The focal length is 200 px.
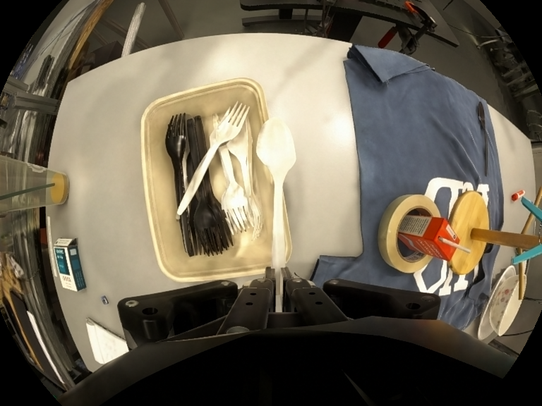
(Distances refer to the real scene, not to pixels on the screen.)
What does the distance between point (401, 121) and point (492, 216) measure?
13.32 inches

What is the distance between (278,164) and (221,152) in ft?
0.364

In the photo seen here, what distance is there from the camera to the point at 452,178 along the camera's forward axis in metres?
0.252

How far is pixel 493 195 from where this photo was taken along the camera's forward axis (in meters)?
0.251

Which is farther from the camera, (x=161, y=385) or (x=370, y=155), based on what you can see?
(x=370, y=155)

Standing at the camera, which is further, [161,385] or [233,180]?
[233,180]

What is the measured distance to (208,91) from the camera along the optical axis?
8.01 inches

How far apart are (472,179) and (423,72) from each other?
229 mm

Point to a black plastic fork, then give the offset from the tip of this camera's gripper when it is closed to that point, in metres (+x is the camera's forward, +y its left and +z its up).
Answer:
(217, 211), offset (0.085, 0.067, 0.048)

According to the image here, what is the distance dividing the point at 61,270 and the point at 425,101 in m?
0.749

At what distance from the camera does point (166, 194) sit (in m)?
0.223

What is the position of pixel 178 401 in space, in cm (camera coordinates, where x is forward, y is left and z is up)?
(1.8, 1.5, -3.1)

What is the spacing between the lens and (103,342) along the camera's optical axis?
238 mm

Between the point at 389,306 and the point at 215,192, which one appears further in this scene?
the point at 215,192

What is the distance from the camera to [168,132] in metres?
0.212

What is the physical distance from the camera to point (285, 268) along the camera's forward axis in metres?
0.135

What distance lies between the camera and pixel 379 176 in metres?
0.246

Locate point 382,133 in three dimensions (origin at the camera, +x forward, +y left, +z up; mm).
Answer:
(246, -160, 100)

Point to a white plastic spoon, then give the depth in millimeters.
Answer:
(272, 143), 148 millimeters

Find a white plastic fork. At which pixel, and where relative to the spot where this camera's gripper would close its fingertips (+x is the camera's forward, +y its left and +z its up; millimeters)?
[224, 136], offset (81, 60, 136)
